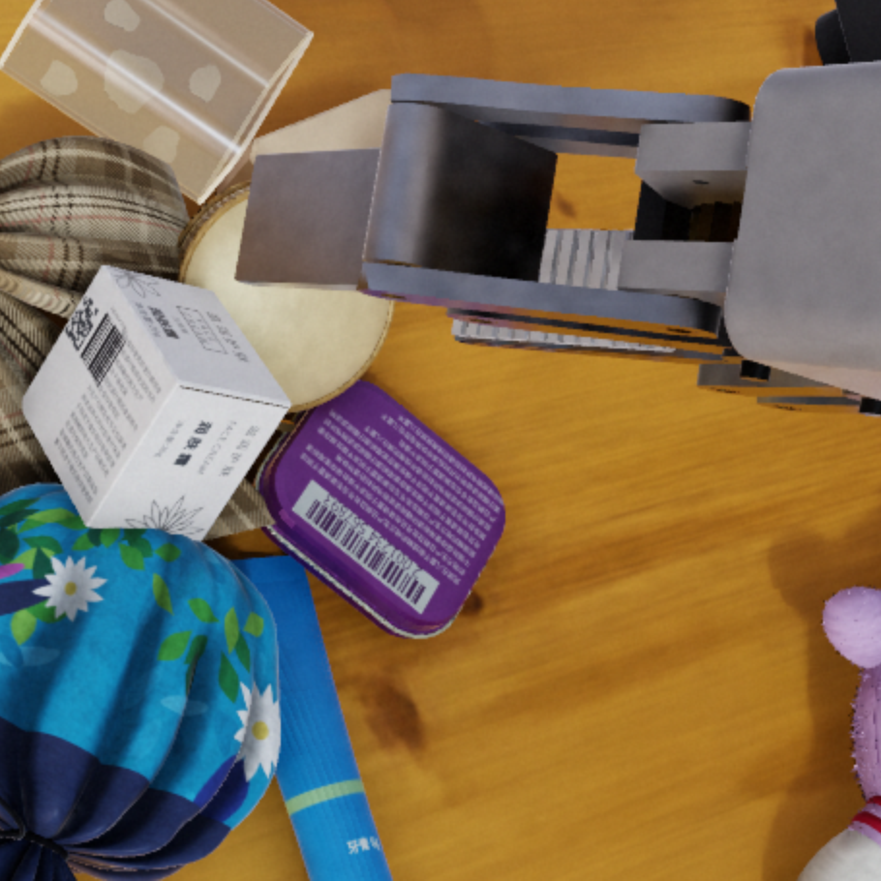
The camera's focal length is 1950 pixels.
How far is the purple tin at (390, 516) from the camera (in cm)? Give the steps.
Physical size ≈ 5.6 cm
Edges: (285, 431), (474, 584)
Size in pixels = √((474 - 285)² + (584 - 431)²) = 243 px
Depth = focal length × physical size / size in pixels = 1950 × 5.6 / 243 = 44.9 cm
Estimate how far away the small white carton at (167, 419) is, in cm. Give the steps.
Physical size ≈ 4.9 cm
Edges: (52, 350), (249, 468)
Size in pixels = √((249 - 52)² + (468 - 350)²) = 230 px
Depth = focal length × physical size / size in pixels = 1950 × 4.9 / 230 = 41.5 cm
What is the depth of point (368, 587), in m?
0.438
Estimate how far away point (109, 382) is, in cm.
39.7
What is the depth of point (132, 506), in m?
0.397
